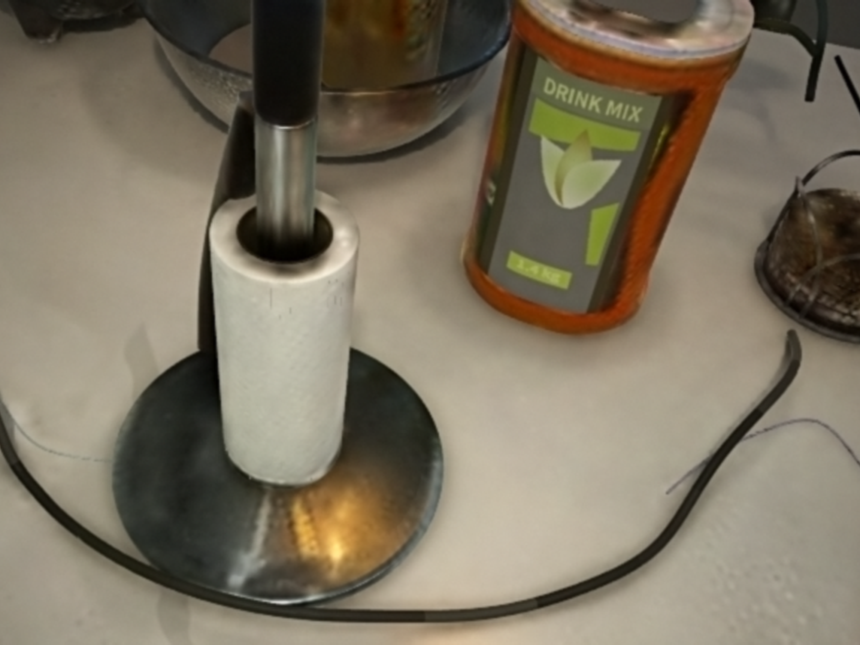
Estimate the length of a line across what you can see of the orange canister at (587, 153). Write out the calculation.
Actual size ≈ 12.3 cm
Edge pixels: (489, 133), (689, 174)
Size in pixels = sqrt((689 - 489)^2 + (174 - 133)^2) = 204 px
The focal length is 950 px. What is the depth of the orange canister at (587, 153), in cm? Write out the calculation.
Distance from the camera = focal length * actual size / size in pixels = 950 * 12.3 / 204 = 57.3 cm
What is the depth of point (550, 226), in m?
0.589
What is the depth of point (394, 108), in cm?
66.8
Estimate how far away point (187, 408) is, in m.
0.550
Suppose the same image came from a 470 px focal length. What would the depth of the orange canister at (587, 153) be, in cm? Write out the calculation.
Distance from the camera = focal length * actual size / size in pixels = 470 * 12.3 / 204 = 28.3 cm
